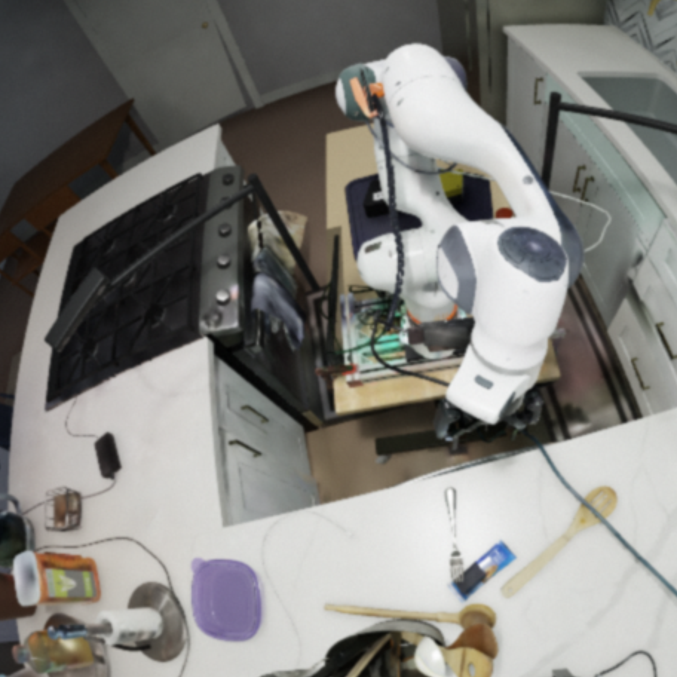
<question>Please tell me the depth of the drawer at (645, 377) as seen from the camera. A rough figure will do.</question>
<answer>135 centimeters.</answer>
<question>The spot at (449, 259) closer than 80 centimeters to the lens? Return a boolean.</question>
<answer>True</answer>
<question>From the camera's point of view, which is nearer: the light wooden spoon at (587, 517) or the spot at (368, 333)?</question>
<answer>The light wooden spoon at (587, 517).</answer>
<question>quick q: the spot at (345, 380) under 51 centimeters from the cam? Return a boolean.</question>
<answer>False</answer>
<question>How far does the spot at (504, 579) lie from the point of view of this shot? A rough figure will do.</question>
<answer>67 centimeters.</answer>
